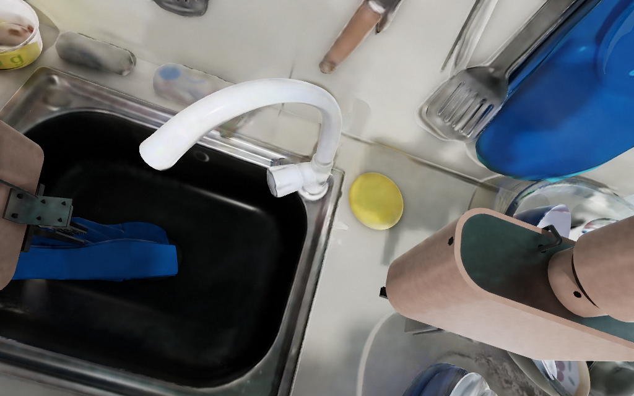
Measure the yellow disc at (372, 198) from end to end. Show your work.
True size ≈ 9.4 cm
Endpoints: (354, 180), (396, 222)
Apparent size = sqrt((396 - 354)^2 + (222 - 180)^2) = 59 px
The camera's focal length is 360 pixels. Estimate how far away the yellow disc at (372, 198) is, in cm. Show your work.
Depth = focal length * true size / apparent size = 360 * 9.4 / 59 = 57.4 cm
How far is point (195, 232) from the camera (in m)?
0.628
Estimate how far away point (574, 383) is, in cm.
45.0
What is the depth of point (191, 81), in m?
0.541
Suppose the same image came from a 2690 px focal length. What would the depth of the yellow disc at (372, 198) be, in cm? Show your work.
Depth = focal length * true size / apparent size = 2690 * 9.4 / 59 = 428.6 cm
